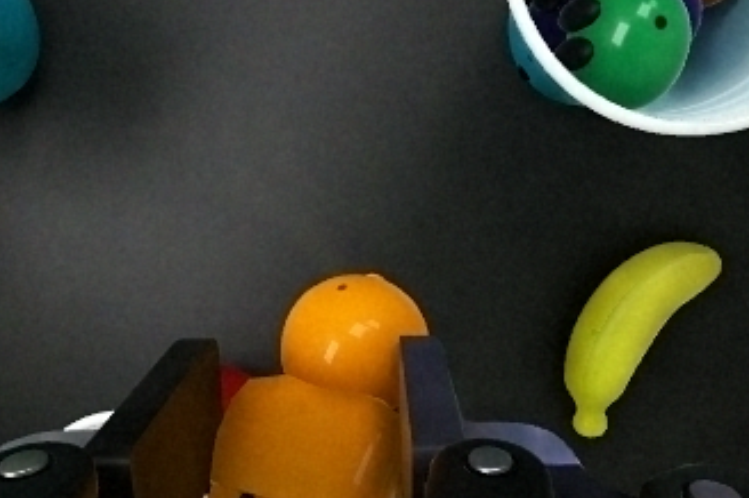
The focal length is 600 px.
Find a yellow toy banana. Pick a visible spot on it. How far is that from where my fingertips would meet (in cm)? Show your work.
Where the fingertips would meet: pixel (311, 387), depth ≈ 10.5 cm
Yellow toy banana: pixel (599, 327), depth ≈ 24.4 cm
Forward = object depth - fingertip depth = 24.4 - 10.5 = 13.9 cm
Right of the fingertips ≈ 10.3 cm
Down from the fingertips ≈ 0.1 cm
Straight-line distance = √(forward² + right² + down²) = √(13.9² + 10.3² + 0.1²) = 17.3 cm
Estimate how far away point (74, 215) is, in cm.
28.1
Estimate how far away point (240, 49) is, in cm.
25.9
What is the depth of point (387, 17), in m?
0.252
